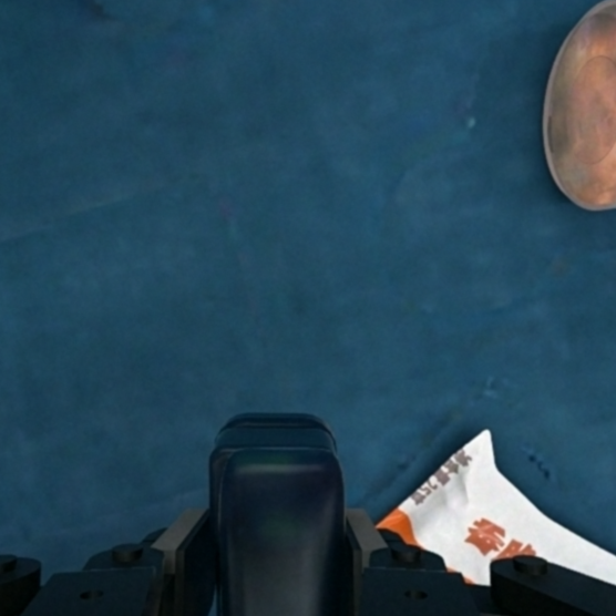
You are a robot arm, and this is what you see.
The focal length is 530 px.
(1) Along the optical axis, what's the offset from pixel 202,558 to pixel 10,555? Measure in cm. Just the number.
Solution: -2.8
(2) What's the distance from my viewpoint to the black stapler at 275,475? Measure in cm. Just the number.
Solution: 10.0
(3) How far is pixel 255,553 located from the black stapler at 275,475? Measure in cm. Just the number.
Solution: 1.4
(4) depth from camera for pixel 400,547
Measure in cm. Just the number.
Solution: 8.6
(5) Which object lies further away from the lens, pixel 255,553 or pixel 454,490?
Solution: pixel 454,490
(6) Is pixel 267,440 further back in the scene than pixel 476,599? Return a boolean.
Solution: True
